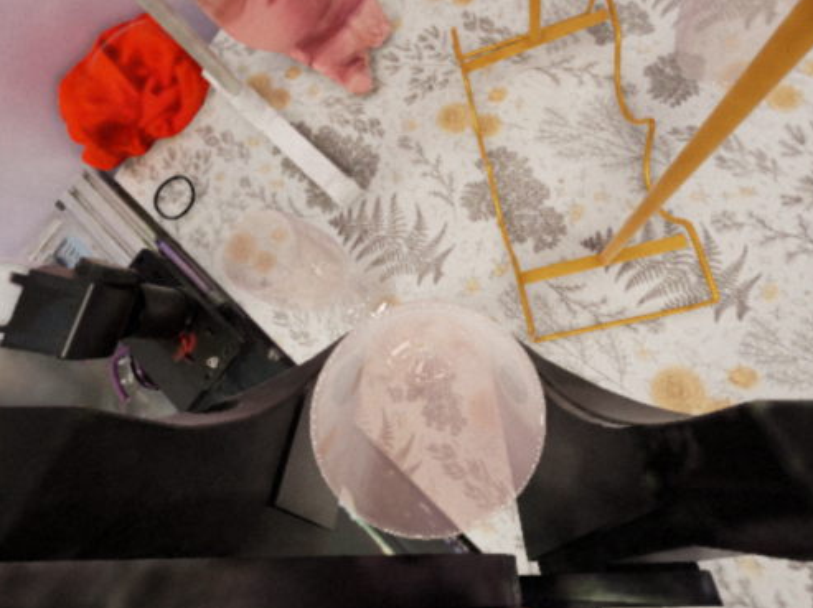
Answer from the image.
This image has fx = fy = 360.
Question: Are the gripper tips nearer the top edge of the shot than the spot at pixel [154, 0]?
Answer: no

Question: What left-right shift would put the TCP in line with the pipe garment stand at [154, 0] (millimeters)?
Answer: left by 241 mm

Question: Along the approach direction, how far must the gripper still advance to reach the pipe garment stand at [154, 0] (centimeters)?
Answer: 33.3 cm

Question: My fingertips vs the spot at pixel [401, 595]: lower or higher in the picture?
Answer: higher

